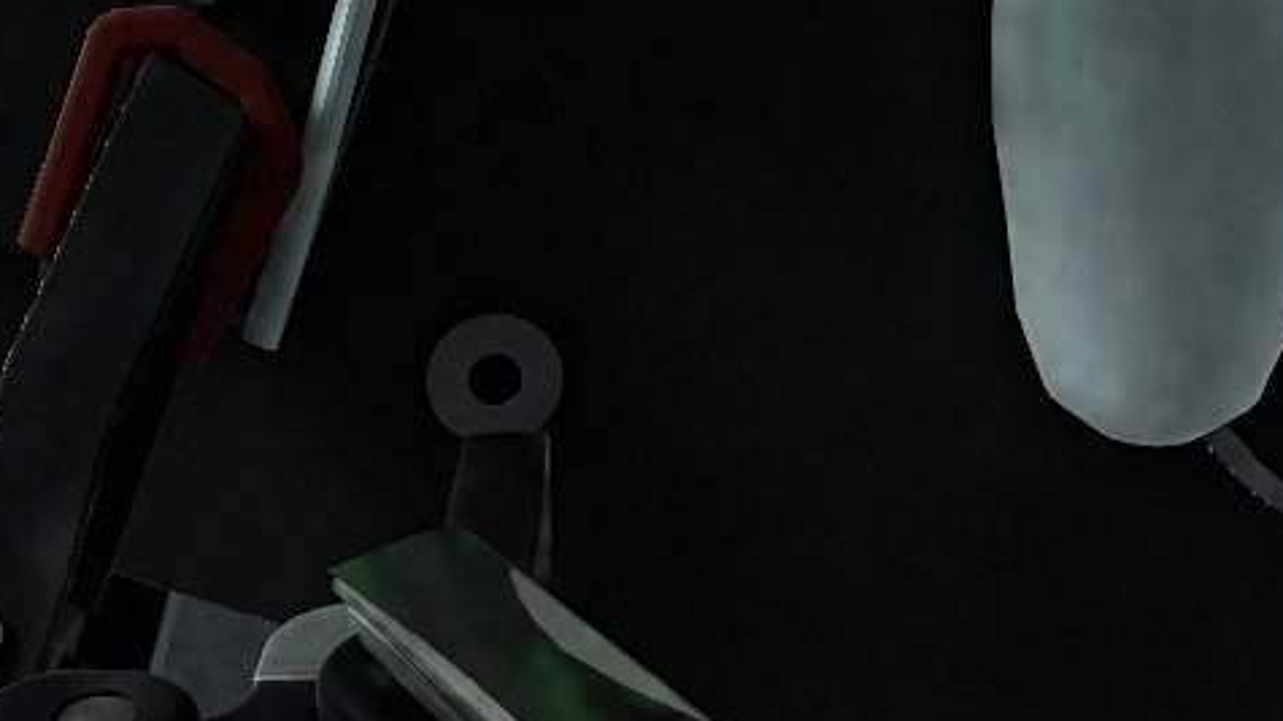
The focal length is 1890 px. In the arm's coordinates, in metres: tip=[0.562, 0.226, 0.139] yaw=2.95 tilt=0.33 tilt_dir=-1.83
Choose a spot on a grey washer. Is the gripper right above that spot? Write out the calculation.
Grey washer: pixel (487, 330)
Going straight down, the gripper lands at: (793, 408)
Gap right in the image ≈ -0.046 m
Gap up in the image ≈ 0.011 m
Image right, in the arm's axes = (cos(yaw), sin(yaw)) = (cos(2.95), sin(2.95)) = (-0.982, 0.190)
Image up, in the arm's axes = (-sin(yaw), cos(yaw)) = (-0.190, -0.982)
Move = gap right × image right + gap up × image up = -0.046 × (-0.982, 0.190) + 0.011 × (-0.190, -0.982) = (0.043, -0.020) m
Target = tip + move = (0.562, 0.226) + (0.043, -0.020) = (0.605, 0.206) m
Distance to move = √(0.043² + (-0.020)²) = 0.047 m
Lined up (within 0.02 m)? 0.047 ≥ 0.02, so no
